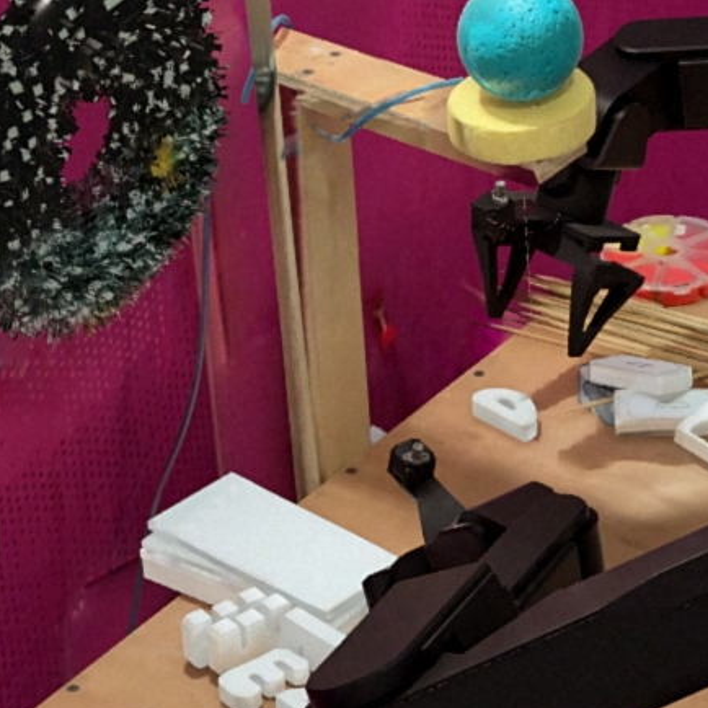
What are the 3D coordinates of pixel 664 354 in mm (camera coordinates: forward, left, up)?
(3784, -248, -1)

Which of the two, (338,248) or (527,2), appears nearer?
(527,2)

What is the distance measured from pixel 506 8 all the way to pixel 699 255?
58.8 centimetres

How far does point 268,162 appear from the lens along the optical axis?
3.511 m

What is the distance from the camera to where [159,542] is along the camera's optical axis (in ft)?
11.685

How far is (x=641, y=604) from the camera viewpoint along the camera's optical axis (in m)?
3.018

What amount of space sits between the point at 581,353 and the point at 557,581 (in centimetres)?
44.5

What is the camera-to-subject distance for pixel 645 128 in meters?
3.599

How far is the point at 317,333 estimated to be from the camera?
360.7 centimetres

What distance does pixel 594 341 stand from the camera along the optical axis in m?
3.815

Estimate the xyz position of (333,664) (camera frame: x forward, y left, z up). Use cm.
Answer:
(308.5, 1.3, -20.2)

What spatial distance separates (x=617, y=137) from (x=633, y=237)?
0.276 feet

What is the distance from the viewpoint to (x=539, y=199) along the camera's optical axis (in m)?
3.616

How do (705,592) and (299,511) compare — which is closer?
(705,592)

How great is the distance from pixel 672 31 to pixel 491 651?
74.1 centimetres

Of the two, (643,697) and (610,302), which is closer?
(643,697)

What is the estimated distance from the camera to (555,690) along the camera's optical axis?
9.934 ft
